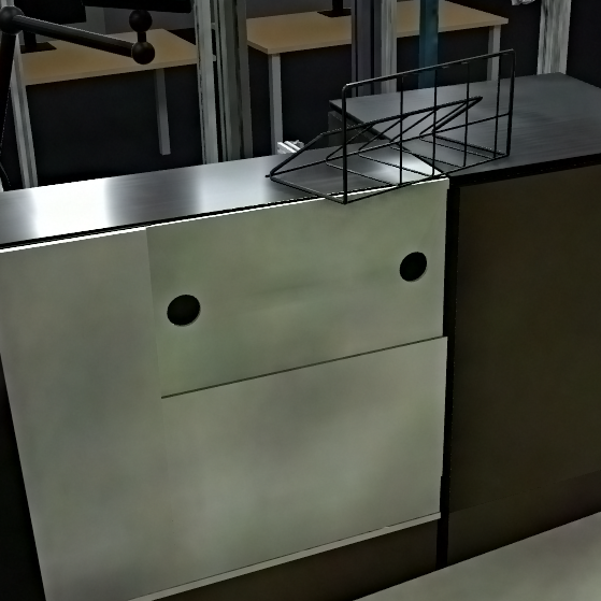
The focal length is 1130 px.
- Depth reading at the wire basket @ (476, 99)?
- About 108.7 cm
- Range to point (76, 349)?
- About 94.8 cm
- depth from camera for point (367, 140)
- About 117.6 cm
